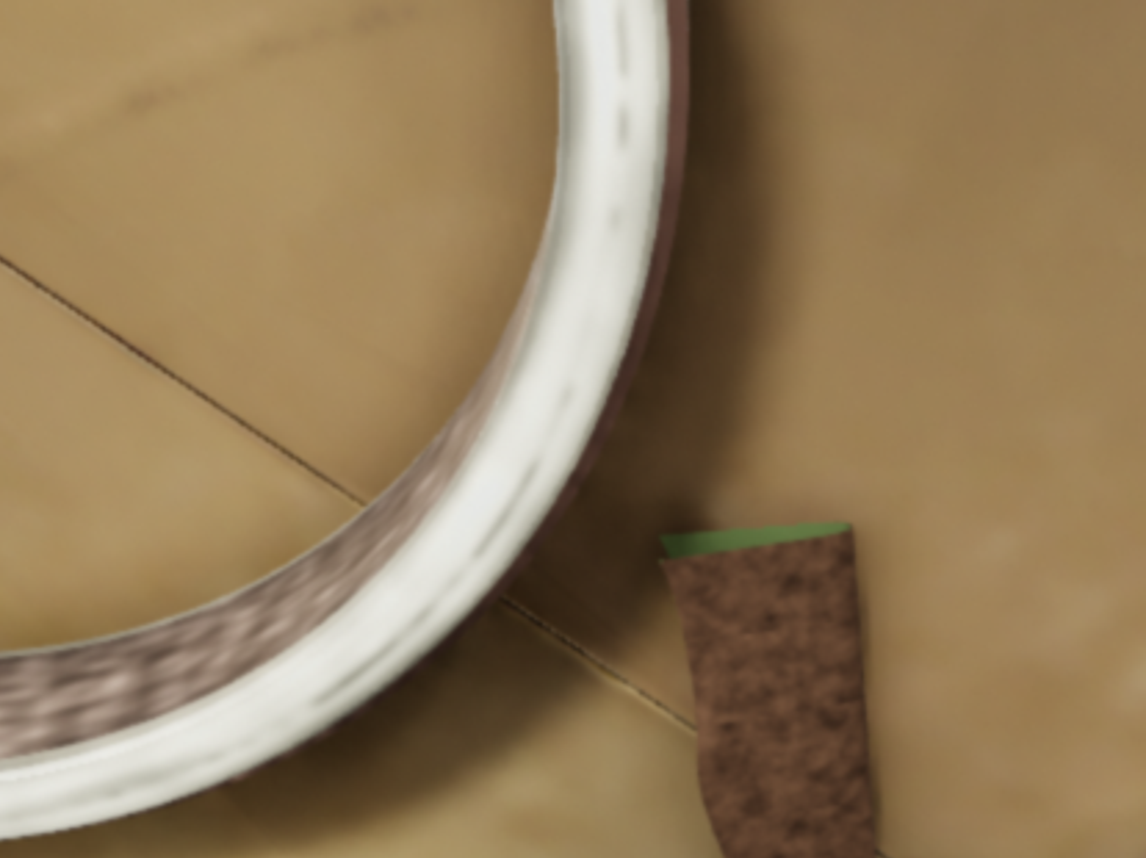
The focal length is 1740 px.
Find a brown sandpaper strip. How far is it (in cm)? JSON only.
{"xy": [779, 773], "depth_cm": 19.3}
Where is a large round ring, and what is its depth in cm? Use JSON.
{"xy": [590, 280], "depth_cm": 14.5}
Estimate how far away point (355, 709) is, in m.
0.170
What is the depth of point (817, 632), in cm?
18.5
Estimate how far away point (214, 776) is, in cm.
17.1
